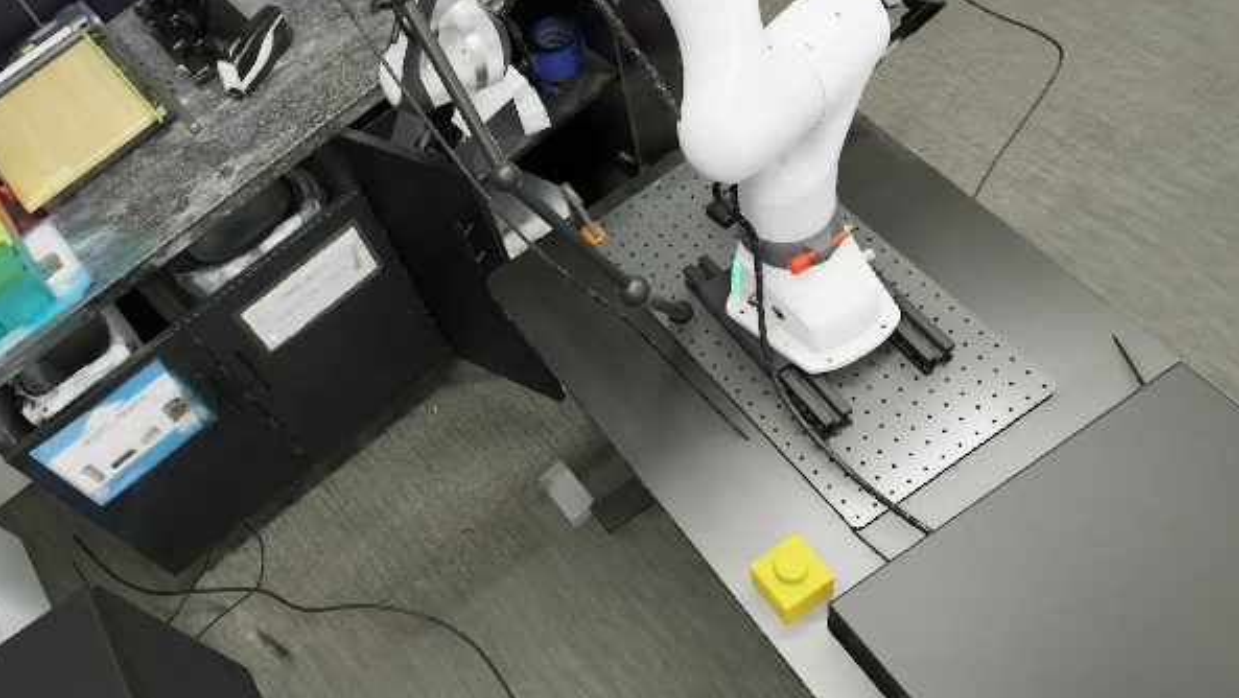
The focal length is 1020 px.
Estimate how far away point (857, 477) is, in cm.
122.4
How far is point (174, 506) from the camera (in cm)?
214.6
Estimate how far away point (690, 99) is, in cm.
103.1
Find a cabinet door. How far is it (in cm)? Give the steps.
Location: (168, 437)
Opposite edges: (88, 516), (244, 392)
Size in the image = √((244 − 88)² + (516 − 392)²) = 199 px
Real size ≈ 39.0 cm
Depth = focal length × real size ÷ size in the image = 1020 × 39.0 ÷ 199 = 199.9 cm
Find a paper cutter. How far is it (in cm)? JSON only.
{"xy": [53, 134], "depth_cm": 182.7}
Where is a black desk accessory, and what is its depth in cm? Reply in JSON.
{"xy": [180, 28], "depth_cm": 188.5}
